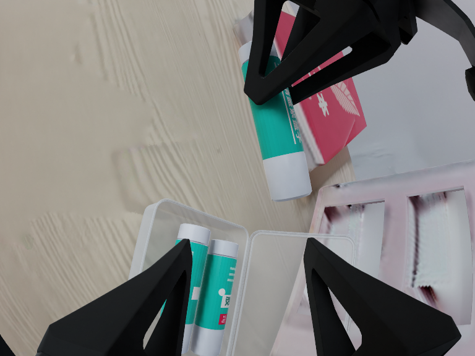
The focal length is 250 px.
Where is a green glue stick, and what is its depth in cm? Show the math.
Pixel: (286, 136)
Edges: (260, 150), (301, 141)
Size in pixels = √((301 − 260)² + (150 − 141)²) = 42 px
True size ≈ 2.4 cm
Depth = focal length × true size ÷ size in pixels = 250 × 2.4 ÷ 42 = 14.3 cm
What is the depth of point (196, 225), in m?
0.17
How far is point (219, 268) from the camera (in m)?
0.18
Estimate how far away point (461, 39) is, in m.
0.07
